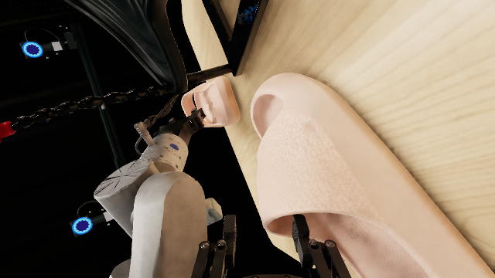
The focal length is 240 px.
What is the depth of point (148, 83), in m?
1.358
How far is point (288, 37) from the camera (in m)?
0.217
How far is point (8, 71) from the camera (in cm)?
124.9
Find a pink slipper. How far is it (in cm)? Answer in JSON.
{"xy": [223, 101], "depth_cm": 41.1}
